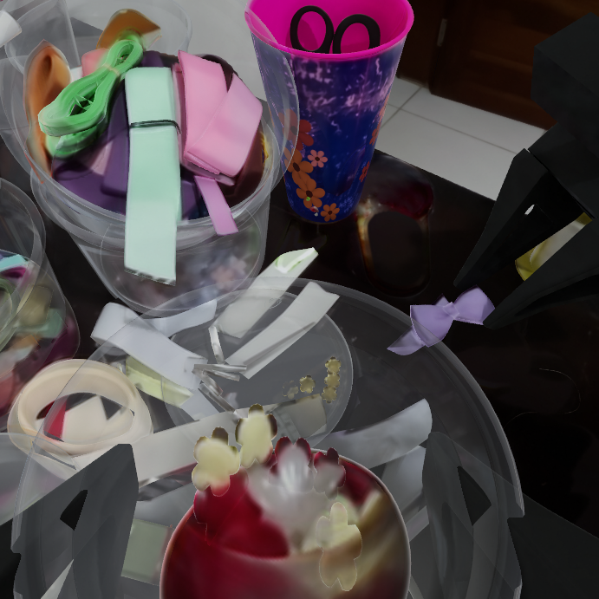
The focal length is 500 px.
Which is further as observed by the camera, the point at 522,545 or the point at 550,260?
the point at 550,260

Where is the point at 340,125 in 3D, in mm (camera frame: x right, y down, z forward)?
(25, -109, 317)

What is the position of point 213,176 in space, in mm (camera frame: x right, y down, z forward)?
(-47, -68, 282)

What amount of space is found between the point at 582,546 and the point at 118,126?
0.279m

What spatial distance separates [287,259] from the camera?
0.378 meters

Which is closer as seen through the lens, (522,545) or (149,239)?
(522,545)

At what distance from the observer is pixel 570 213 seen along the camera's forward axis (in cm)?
27.8

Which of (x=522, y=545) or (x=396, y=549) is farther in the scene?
(x=396, y=549)

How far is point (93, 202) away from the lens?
26.2 centimetres

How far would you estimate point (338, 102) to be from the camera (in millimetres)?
301

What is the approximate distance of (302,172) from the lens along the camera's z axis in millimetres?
360

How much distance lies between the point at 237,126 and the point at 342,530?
224 millimetres

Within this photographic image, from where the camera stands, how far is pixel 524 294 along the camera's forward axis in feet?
0.822

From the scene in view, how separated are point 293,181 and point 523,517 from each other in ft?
1.078

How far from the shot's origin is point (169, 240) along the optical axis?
9.37 inches

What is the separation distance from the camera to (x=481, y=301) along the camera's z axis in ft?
0.933

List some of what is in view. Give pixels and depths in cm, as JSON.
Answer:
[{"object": "green ribbon hank", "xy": [58, 118], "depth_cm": 23.3}, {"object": "mint ribbon hank", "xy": [155, 159], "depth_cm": 26.0}, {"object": "pink ribbon hank", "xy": [234, 119], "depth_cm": 27.4}, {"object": "black handled scissors", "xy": [374, 35], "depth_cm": 32.9}]

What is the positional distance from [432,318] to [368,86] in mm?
141
